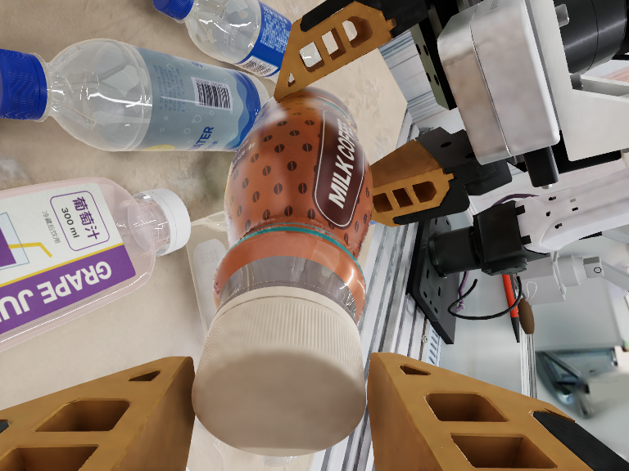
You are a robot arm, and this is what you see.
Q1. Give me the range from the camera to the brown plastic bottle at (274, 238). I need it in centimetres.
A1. around 10.0 centimetres

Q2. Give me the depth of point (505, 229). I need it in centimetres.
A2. around 51.3 centimetres

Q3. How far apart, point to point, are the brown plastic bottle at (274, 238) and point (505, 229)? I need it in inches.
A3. around 19.0 inches

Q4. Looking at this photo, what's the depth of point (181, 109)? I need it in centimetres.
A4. around 24.7 centimetres

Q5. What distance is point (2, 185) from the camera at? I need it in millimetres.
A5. around 214 millimetres

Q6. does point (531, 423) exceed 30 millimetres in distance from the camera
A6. yep

